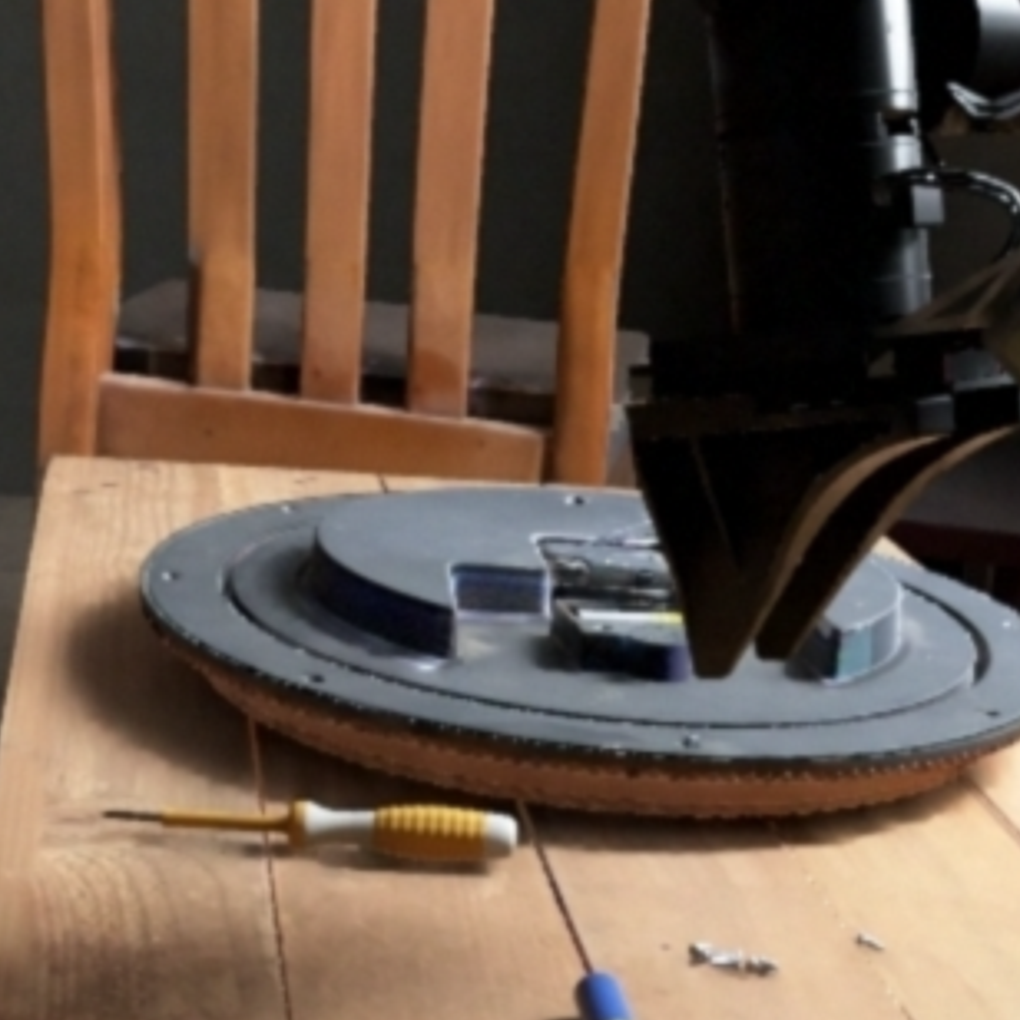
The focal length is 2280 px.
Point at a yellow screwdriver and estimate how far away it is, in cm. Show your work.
Pixel: (452, 846)
Edge pixels: (162, 825), (516, 835)
Span in pixels = √((516 - 162)² + (835 - 825)²) = 354 px
Real span ≈ 11.9 cm
Distance from the camera = focal length × real span / span in pixels = 2280 × 11.9 / 354 = 76.6 cm
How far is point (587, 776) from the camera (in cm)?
81.8
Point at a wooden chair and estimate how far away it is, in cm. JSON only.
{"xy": [147, 356], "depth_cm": 166.9}
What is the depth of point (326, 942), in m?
0.706
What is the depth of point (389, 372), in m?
1.672
